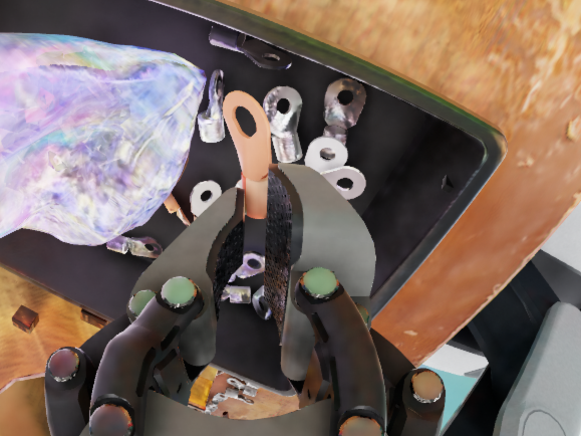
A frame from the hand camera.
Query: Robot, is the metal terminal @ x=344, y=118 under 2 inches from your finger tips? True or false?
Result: false
